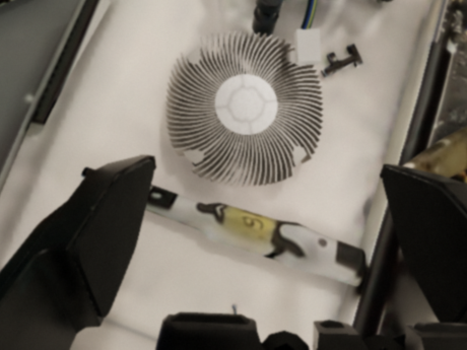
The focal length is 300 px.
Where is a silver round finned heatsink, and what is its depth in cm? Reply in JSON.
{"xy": [208, 95], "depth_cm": 15.8}
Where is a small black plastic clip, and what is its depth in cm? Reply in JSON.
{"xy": [355, 58], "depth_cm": 18.4}
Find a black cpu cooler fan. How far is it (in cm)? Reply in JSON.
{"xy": [264, 19], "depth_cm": 16.4}
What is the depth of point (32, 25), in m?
0.14
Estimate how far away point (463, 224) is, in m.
0.07
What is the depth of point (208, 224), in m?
0.15
